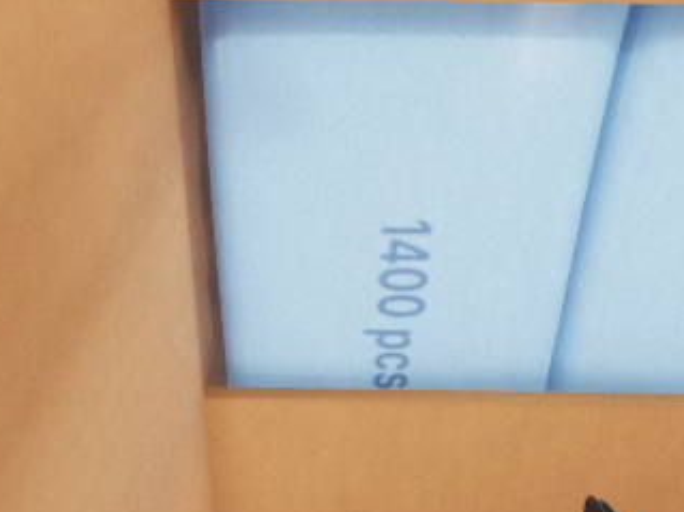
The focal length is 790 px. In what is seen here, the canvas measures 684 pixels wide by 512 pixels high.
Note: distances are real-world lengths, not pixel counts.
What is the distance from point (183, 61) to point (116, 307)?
0.05m

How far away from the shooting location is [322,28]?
0.487ft

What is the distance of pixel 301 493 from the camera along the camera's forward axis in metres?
0.22

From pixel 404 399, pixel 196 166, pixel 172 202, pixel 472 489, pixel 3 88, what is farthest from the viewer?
pixel 472 489

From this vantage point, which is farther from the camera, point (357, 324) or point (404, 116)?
point (357, 324)

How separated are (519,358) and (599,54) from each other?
79 millimetres

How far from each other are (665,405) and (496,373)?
0.04 meters

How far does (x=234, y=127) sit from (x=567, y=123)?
0.07 metres

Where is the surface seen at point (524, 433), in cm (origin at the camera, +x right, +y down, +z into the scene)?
(4.6, 4.5, 20.5)

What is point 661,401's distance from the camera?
0.655ft

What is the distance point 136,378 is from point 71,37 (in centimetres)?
6.6

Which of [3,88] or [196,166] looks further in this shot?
[196,166]

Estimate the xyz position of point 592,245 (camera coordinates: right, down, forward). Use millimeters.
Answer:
(56, -3, 181)

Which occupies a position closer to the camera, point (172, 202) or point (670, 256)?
point (172, 202)

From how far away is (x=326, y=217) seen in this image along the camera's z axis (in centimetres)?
17.3

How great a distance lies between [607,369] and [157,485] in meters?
0.11

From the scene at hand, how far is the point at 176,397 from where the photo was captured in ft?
0.57

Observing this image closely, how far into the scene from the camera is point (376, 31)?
0.15 m

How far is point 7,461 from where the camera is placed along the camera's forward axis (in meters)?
0.10

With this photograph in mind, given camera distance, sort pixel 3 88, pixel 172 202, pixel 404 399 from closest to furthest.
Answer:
pixel 3 88, pixel 172 202, pixel 404 399

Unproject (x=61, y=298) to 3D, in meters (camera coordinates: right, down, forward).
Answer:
(-0.039, 0.006, 0.110)

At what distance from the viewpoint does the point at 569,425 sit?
20.3 centimetres

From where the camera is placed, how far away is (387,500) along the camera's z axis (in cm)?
22.1
